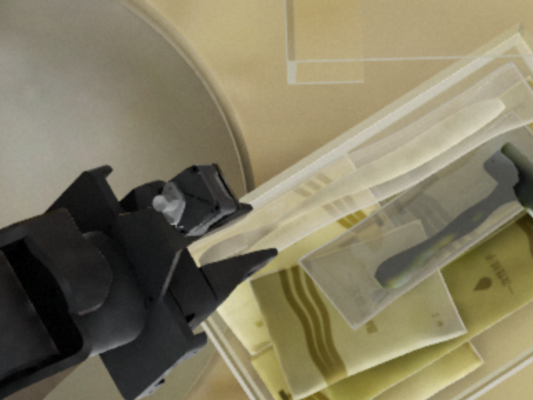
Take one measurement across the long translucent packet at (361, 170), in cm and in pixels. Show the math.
Real span ≈ 2.9 cm
Endpoints: (352, 151), (378, 201)
Apparent span = √((378 - 352)² + (201 - 151)²) = 56 px
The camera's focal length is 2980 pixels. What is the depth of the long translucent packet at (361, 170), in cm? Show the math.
Distance = focal length · real span / apparent span = 2980 · 2.9 / 56 = 154.3 cm
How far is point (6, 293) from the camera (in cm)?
137.6
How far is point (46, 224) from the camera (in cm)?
140.7
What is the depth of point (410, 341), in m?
1.552
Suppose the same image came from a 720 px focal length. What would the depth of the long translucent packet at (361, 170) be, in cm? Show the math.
Distance = focal length · real span / apparent span = 720 · 2.9 / 56 = 37.3 cm
